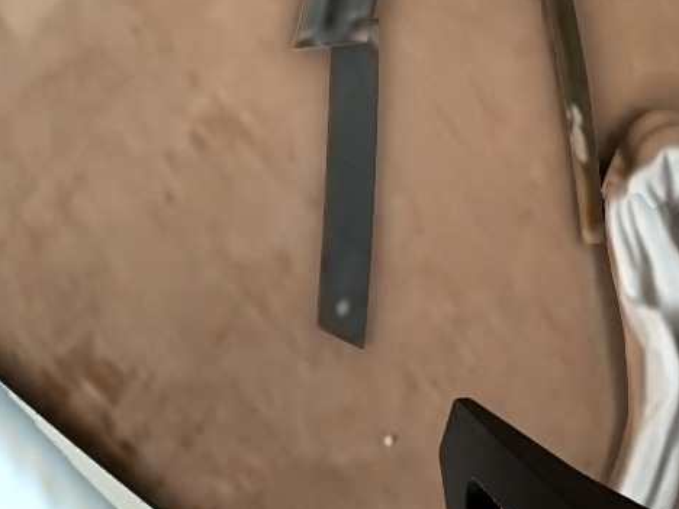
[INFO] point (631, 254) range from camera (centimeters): 22
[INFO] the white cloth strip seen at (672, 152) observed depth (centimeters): 22
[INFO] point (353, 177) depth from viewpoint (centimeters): 21
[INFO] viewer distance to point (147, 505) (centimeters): 21
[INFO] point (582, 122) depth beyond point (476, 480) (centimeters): 12
